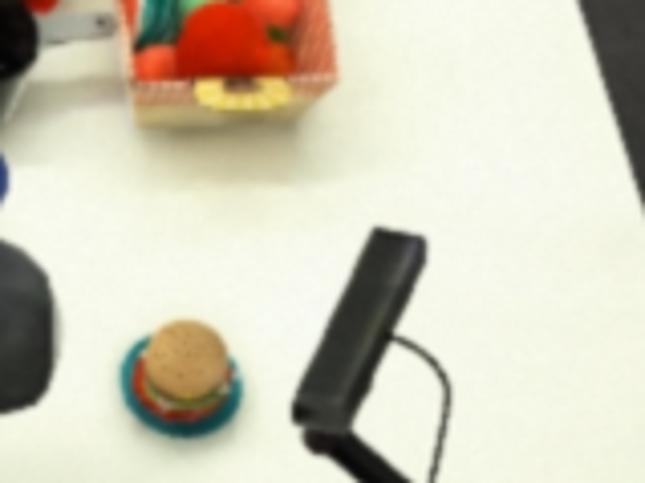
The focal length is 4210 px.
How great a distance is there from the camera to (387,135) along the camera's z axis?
353.9 centimetres

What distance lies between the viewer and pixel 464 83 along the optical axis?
358.2cm

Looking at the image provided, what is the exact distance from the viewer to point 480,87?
11.755 feet

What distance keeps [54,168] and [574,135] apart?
1.472ft

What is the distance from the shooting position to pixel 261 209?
347.9 centimetres

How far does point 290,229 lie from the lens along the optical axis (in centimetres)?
347.4

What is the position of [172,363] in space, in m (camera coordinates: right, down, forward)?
(-0.118, 0.096, 3.311)

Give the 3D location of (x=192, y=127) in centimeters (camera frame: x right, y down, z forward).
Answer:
(-10.8, -9.5, 350.8)

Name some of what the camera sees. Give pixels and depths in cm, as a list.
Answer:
- red toy food [200,38]: 343.2 cm
- checkered basket [164,107]: 345.3 cm
- burger toy [192,391]: 331.1 cm

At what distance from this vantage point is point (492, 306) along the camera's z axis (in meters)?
3.471

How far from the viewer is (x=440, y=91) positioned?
3.573 metres

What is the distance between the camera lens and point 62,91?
350.3 centimetres

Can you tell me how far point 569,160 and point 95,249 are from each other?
42.2 cm
